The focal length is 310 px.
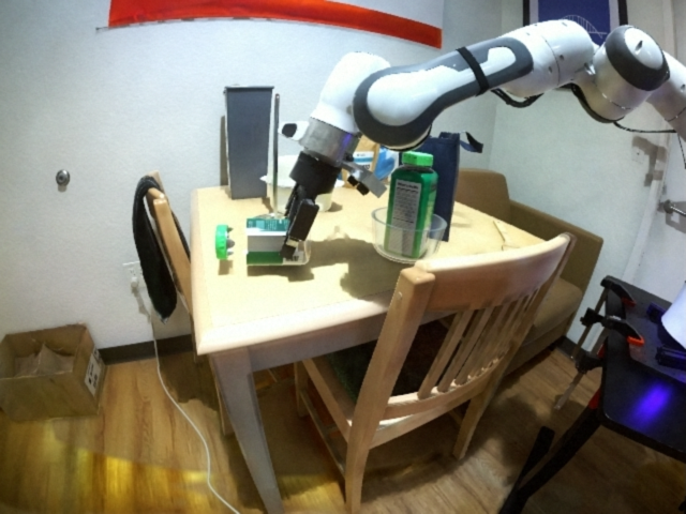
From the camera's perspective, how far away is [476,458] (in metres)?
0.900

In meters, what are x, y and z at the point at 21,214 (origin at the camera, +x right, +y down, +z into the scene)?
(-1.273, -0.168, 0.743)

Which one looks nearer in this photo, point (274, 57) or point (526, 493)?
point (526, 493)

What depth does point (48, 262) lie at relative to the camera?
871 mm

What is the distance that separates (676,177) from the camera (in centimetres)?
79.6

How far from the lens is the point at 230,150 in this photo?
85.1 centimetres

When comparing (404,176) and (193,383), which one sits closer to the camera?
(404,176)

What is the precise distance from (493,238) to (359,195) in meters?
0.480

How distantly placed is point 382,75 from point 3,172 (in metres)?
1.402

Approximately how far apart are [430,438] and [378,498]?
0.320 m

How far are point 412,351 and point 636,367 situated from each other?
0.560m

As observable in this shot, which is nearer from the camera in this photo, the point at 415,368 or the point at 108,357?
the point at 415,368

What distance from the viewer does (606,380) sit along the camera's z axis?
0.327 m

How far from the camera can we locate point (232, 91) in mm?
770

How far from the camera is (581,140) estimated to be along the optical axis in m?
1.154

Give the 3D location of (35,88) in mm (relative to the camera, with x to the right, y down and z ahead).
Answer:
(-1119, -615, 599)

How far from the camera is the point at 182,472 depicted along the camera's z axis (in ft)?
2.564
